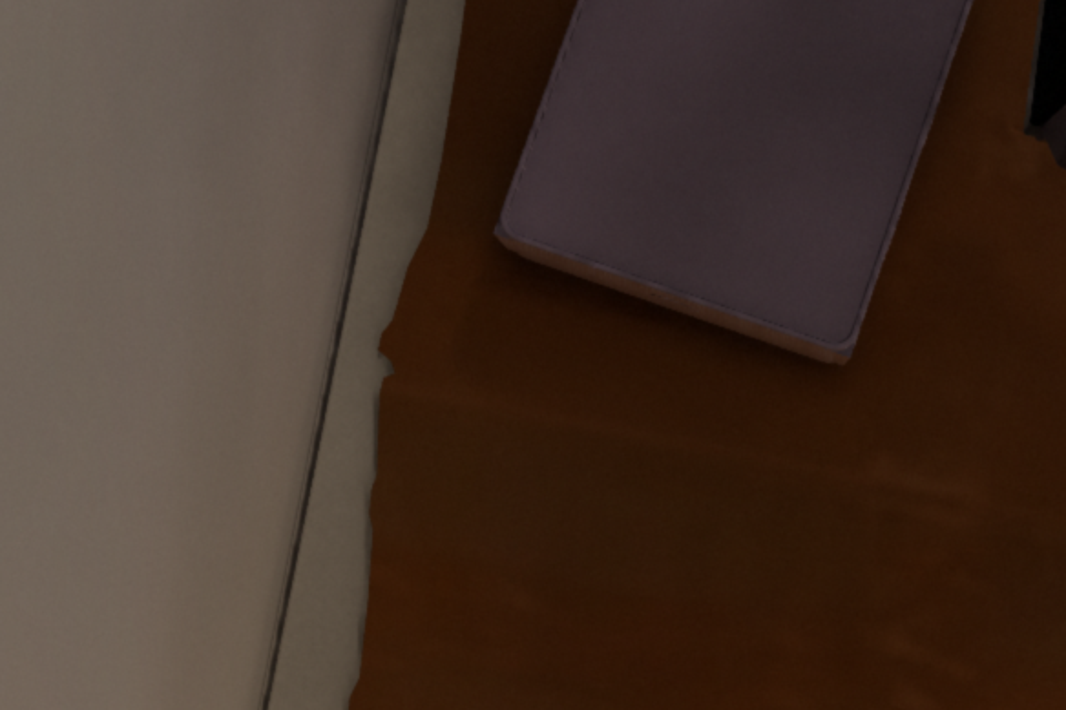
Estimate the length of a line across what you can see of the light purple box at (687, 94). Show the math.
True span ≈ 14.1 cm
Edge pixels: (558, 49), (913, 173)
Apparent span = sqrt((913 - 558)^2 + (173 - 49)^2) = 376 px
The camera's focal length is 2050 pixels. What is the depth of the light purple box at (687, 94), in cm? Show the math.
Depth = focal length * true span / apparent span = 2050 * 14.1 / 376 = 76.9 cm
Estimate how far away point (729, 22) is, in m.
0.771
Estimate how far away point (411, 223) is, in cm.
81.8
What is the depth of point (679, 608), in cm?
80.2
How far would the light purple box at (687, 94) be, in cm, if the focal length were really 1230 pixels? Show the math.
Depth = focal length * true span / apparent span = 1230 * 14.1 / 376 = 46.1 cm
